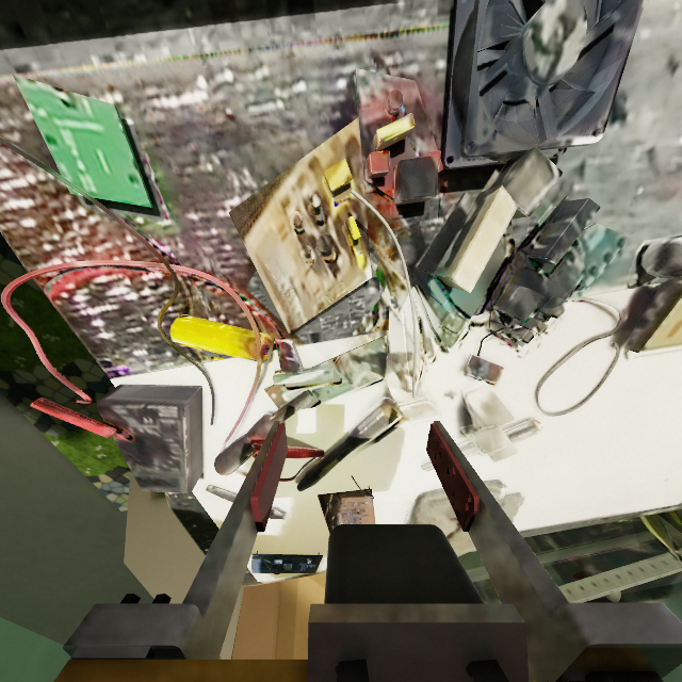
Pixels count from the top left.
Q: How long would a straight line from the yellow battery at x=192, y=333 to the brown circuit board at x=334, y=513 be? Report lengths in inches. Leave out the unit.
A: 11.0
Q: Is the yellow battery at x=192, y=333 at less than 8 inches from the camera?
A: yes
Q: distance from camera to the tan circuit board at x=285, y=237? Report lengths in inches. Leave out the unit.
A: 5.4
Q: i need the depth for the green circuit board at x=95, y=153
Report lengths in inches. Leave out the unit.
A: 4.5
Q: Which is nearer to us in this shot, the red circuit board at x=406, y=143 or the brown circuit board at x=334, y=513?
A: red circuit board
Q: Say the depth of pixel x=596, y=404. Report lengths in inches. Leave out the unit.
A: 9.5
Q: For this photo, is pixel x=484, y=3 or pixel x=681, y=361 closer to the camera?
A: pixel x=484, y=3
